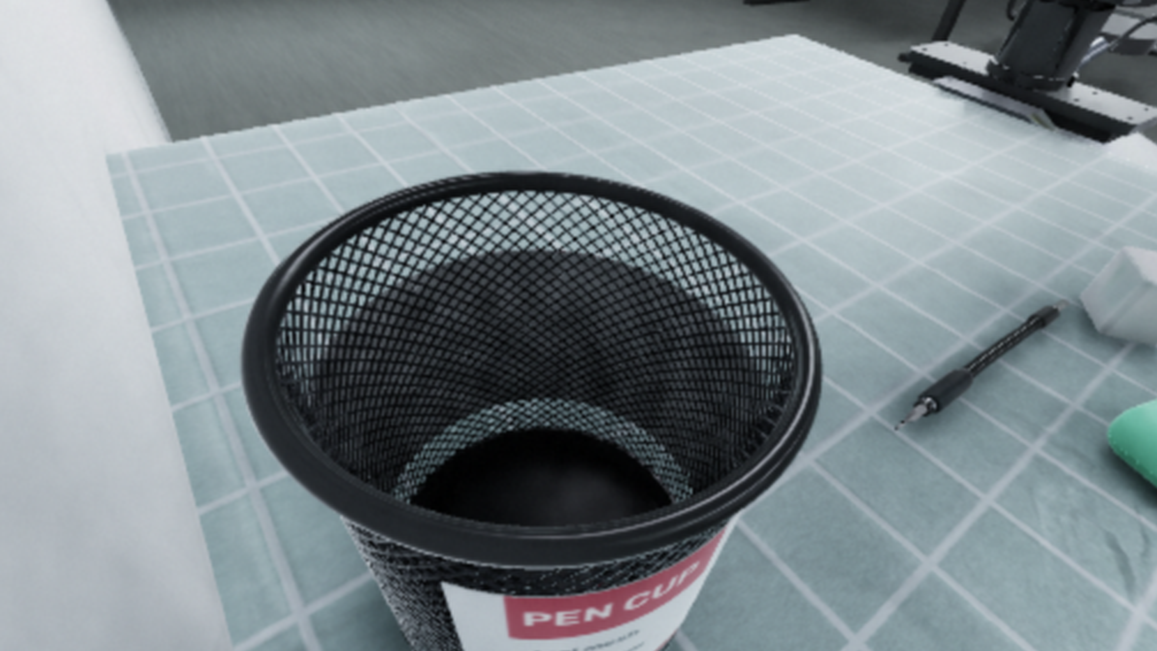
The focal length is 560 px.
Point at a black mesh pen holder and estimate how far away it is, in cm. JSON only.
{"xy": [509, 619], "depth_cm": 8.1}
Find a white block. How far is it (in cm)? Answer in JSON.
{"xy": [1148, 316], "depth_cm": 24.9}
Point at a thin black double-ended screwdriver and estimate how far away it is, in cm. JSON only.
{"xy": [935, 396], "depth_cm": 21.0}
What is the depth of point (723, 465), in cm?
12.8
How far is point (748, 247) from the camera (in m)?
0.108
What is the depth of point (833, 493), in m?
0.186
